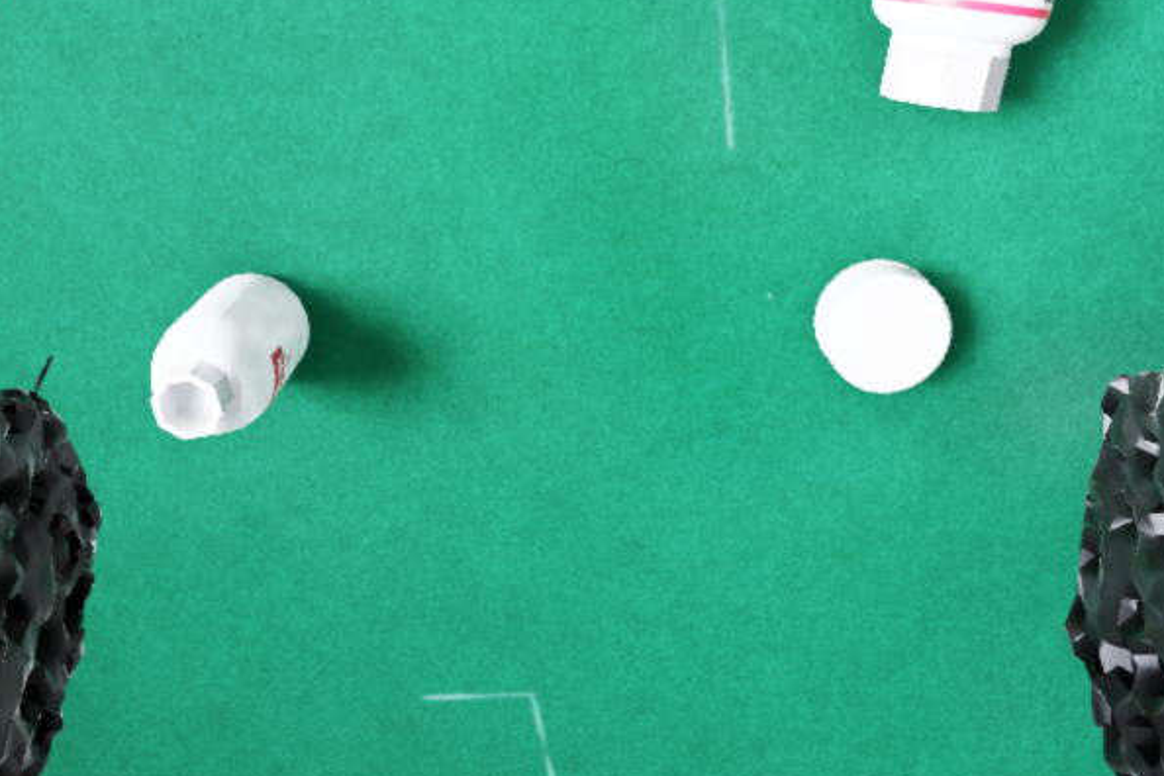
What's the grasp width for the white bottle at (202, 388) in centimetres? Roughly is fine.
3
